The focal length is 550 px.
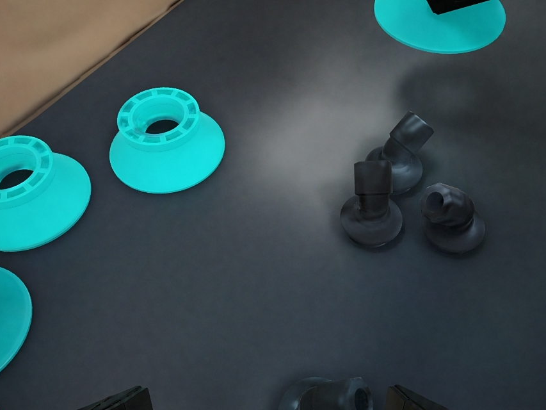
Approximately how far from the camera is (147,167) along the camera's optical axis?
281mm

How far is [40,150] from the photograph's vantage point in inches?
10.96

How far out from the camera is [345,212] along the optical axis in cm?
26.1

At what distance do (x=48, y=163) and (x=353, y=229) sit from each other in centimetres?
15.2

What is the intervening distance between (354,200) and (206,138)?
3.38 inches

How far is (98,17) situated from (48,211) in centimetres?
14.3

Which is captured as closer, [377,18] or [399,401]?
[399,401]

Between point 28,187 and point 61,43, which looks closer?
point 28,187

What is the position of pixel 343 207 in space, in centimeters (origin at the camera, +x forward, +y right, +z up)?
(26.4, 3.4, -0.1)

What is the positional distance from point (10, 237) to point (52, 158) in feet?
0.139

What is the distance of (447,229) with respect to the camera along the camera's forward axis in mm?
249

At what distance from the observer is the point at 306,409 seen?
0.193m

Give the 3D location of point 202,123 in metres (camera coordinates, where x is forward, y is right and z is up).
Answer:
(0.290, -0.037, 0.043)

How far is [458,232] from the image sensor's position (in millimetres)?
248

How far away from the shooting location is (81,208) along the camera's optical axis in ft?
0.917

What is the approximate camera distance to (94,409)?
4.12 inches

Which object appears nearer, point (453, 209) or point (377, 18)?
point (453, 209)
